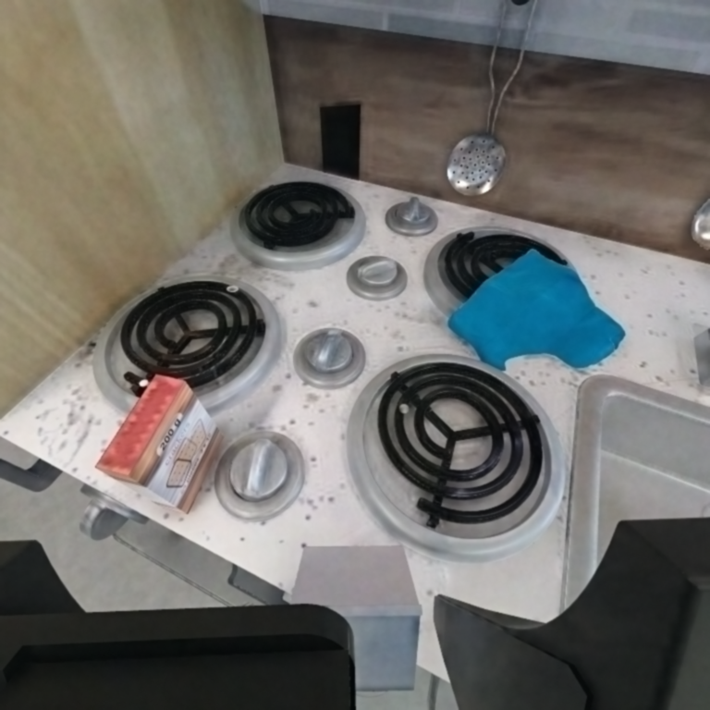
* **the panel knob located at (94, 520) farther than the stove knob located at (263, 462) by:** 3.5 centimetres
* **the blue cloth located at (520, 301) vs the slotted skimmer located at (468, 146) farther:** the slotted skimmer
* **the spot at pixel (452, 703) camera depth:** 26.1 centimetres
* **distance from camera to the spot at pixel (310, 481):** 22.4 centimetres
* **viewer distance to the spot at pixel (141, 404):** 17.5 centimetres
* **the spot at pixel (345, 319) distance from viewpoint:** 30.0 centimetres
